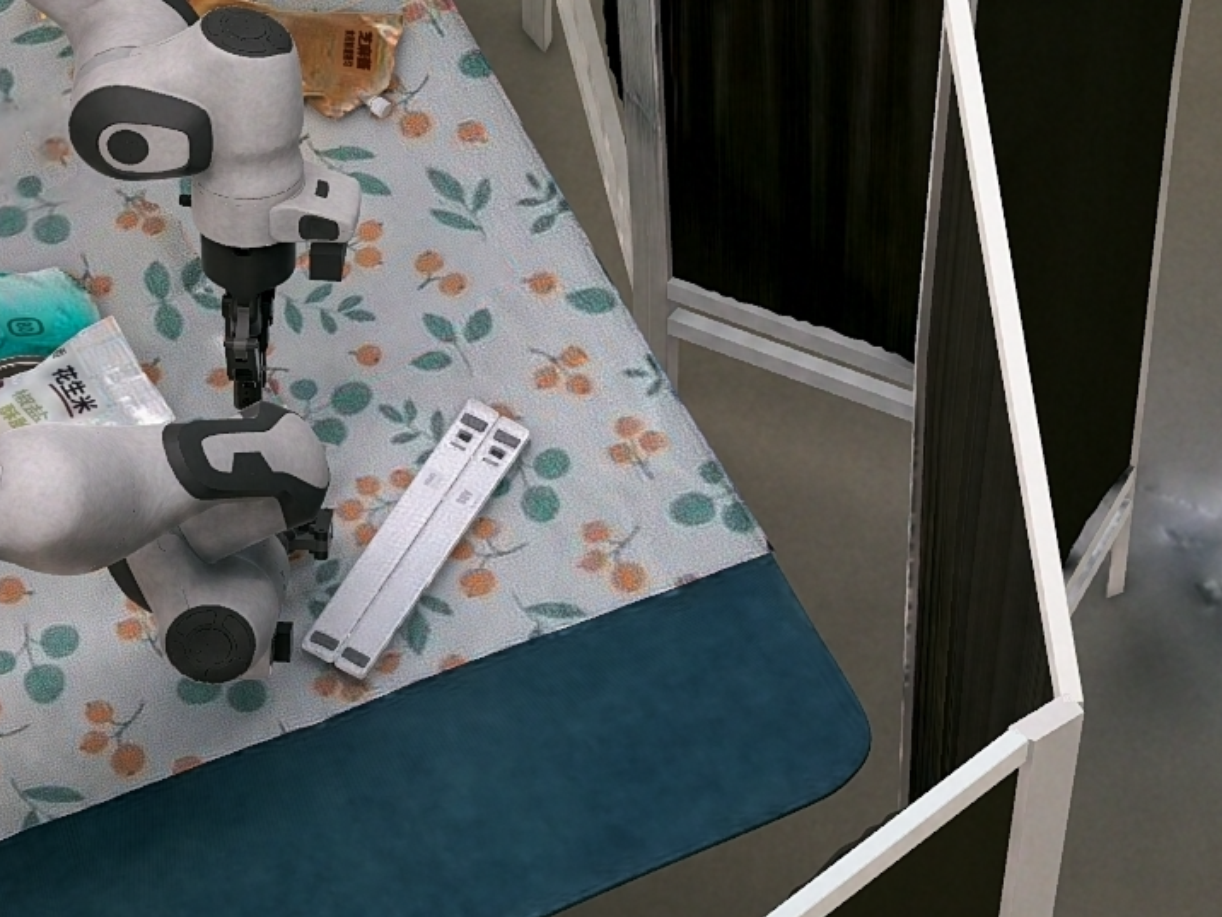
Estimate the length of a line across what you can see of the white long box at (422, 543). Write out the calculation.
Real span ~ 6.2 cm
Edge pixels: (386, 519), (445, 559)
Span in the image = sqrt((445 - 386)**2 + (559 - 519)**2) = 71 px
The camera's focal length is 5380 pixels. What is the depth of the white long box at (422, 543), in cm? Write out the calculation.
Distance = focal length * real span / span in the image = 5380 * 6.2 / 71 = 469.8 cm
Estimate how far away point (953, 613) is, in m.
4.07
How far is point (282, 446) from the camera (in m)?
4.09
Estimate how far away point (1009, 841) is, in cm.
346.3
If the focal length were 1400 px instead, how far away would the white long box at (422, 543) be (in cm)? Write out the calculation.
Distance = focal length * real span / span in the image = 1400 * 6.2 / 71 = 122.3 cm
